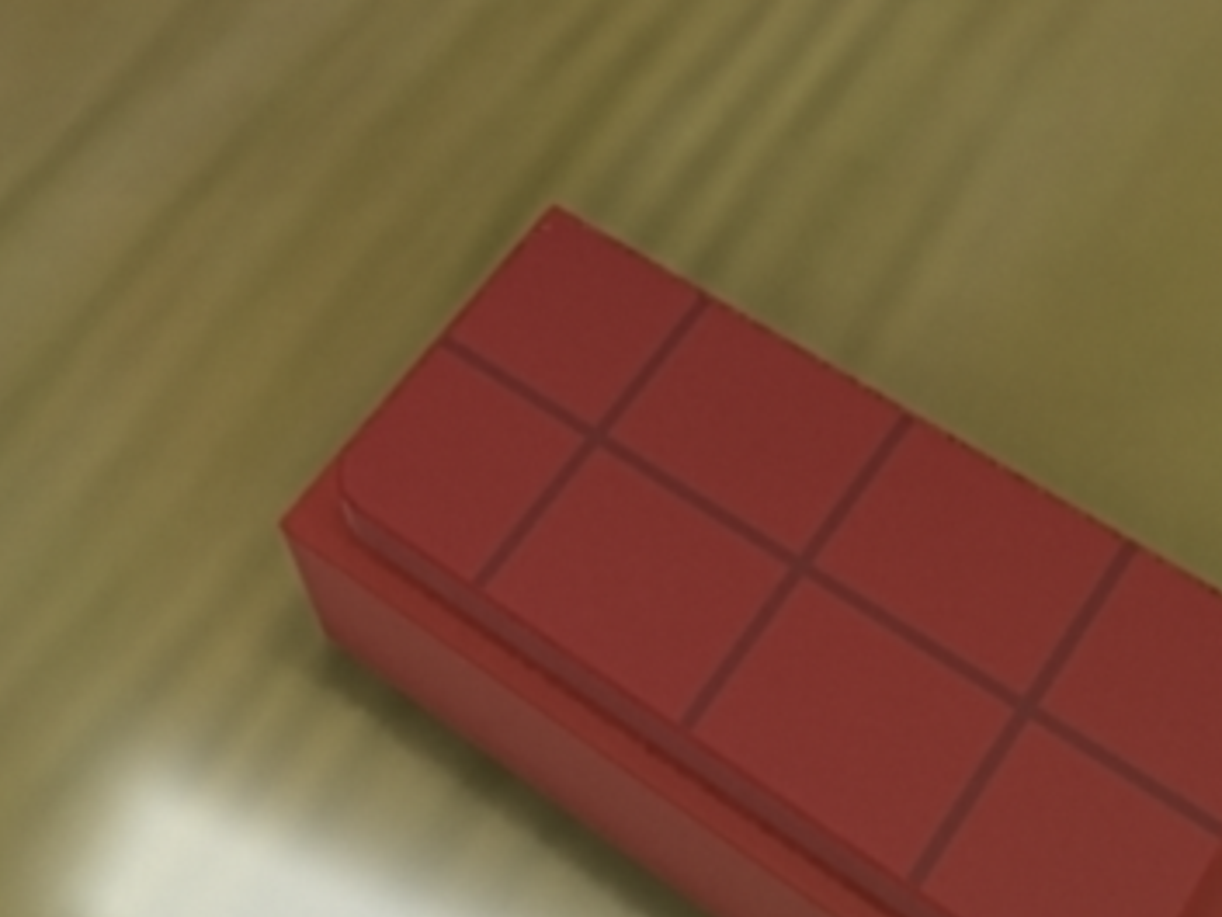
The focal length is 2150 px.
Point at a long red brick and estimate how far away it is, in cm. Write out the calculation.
Location: (793, 606)
Edges: (660, 878), (970, 444)
Size in the image = sqrt((970 - 660)^2 + (878 - 444)^2) = 533 px
True size: about 3.6 cm
Distance from the camera = focal length * true size / size in the image = 2150 * 3.6 / 533 = 14.5 cm
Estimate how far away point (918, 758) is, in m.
0.13
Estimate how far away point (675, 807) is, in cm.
13.4
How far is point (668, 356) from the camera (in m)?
0.14
